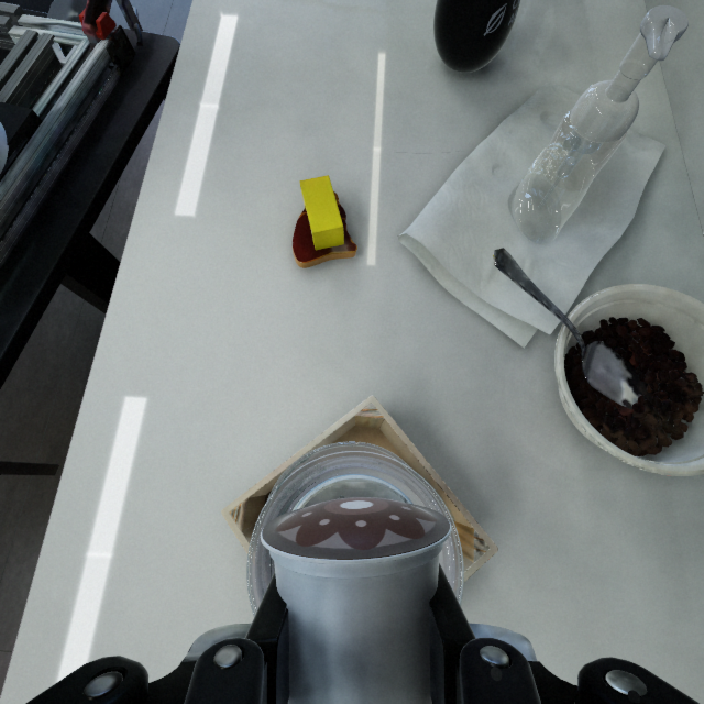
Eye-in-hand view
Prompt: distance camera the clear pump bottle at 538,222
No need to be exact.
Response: Around 0.38 m.

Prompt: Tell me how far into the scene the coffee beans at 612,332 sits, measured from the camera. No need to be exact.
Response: Maybe 0.34 m.

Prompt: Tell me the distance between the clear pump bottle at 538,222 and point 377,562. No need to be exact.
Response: It comes to 0.38 m.

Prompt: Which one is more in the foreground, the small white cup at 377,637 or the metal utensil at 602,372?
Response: The closer one is the small white cup.

